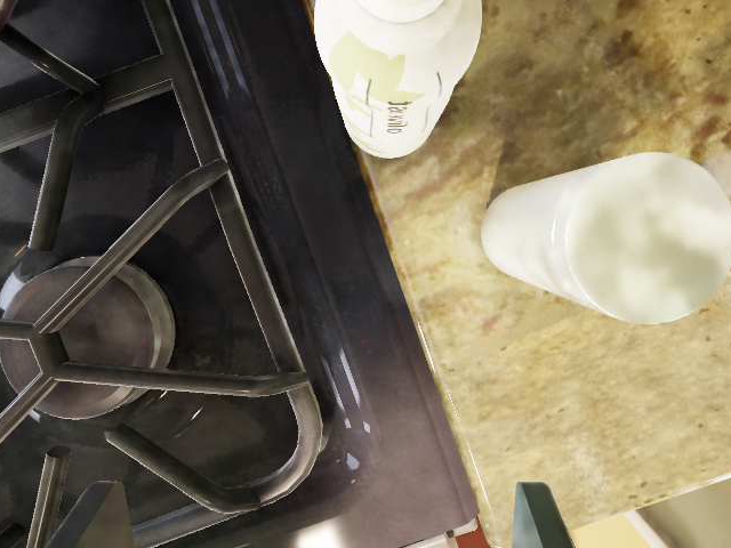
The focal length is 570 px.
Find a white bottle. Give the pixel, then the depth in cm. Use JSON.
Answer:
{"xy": [416, 80], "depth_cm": 16.7}

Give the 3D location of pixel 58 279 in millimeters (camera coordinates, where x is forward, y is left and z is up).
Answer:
(306, 162, -3)

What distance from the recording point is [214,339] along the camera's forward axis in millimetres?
344

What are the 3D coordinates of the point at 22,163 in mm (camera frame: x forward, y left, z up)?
(341, 201, 65)

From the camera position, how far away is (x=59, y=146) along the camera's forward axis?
27.1cm

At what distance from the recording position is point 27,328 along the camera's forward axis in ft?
0.918

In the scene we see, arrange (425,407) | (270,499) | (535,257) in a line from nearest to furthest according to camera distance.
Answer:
(535,257)
(270,499)
(425,407)

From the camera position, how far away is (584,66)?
320mm

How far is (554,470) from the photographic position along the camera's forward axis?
0.341 meters

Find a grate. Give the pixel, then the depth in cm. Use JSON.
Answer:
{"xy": [74, 110], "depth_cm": 27.4}

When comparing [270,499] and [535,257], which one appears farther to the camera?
[270,499]

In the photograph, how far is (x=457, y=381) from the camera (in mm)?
337

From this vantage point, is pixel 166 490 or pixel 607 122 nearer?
pixel 607 122

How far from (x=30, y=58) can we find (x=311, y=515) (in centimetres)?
28.0

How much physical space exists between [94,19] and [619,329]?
13.87 inches

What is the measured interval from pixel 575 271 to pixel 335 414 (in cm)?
20.8

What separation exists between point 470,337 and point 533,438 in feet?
0.239

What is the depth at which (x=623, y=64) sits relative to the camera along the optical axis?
0.319 m

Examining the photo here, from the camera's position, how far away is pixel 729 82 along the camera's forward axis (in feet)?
1.044
